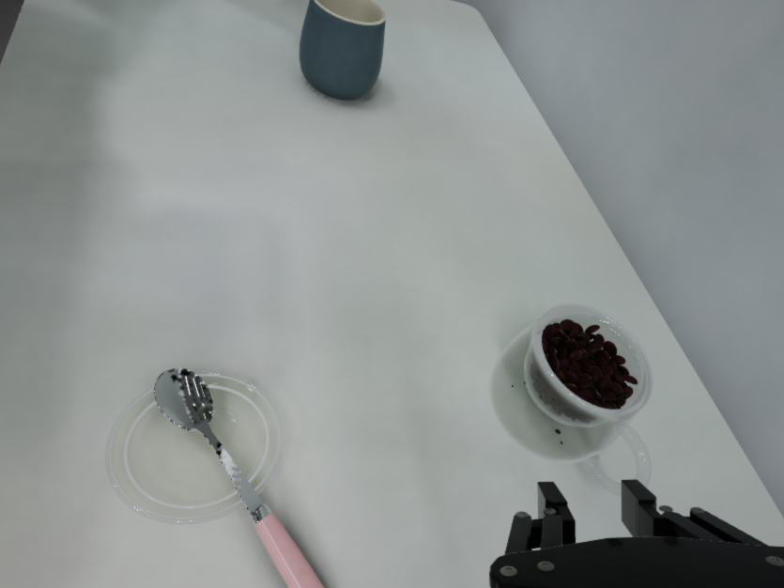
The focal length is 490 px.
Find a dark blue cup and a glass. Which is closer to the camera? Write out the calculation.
Dark blue cup: pixel (336, 24), depth ≈ 49.8 cm
Glass: pixel (535, 386), depth ≈ 32.8 cm
Depths: 32.8 < 49.8
Answer: glass
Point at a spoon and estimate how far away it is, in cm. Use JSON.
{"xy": [189, 403], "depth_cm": 28.6}
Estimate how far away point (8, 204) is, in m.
0.35
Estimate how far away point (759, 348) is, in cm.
45.4
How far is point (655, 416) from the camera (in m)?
0.44
